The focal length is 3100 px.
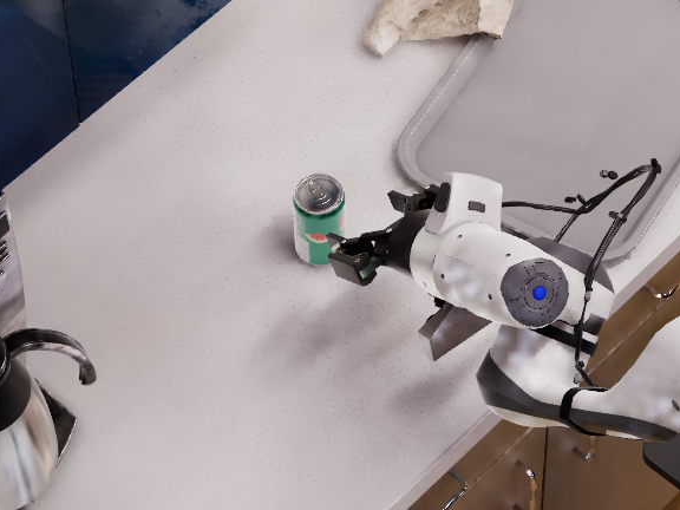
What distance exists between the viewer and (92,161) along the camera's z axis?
3540 mm

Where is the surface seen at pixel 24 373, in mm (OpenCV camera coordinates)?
(-324, 122, 3185)

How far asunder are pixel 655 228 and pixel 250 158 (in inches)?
18.37

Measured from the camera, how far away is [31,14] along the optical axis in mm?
2682

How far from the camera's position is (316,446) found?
3.317 m

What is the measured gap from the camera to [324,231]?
3.391 m

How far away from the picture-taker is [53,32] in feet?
8.944

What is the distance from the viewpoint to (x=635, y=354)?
368.7 cm

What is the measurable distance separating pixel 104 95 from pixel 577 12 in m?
0.944

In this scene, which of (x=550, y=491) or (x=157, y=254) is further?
(x=550, y=491)

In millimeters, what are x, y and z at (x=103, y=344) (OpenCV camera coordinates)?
(-259, 97, 3397)

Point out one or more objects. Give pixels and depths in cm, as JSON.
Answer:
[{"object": "green soda can", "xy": [322, 202], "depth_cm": 337.6}]

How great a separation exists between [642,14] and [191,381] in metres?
0.721

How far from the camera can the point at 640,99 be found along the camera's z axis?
357.2cm

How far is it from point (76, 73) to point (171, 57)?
832 mm

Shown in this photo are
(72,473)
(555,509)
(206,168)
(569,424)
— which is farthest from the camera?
(555,509)

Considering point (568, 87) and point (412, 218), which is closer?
point (412, 218)

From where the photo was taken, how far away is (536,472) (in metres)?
3.659
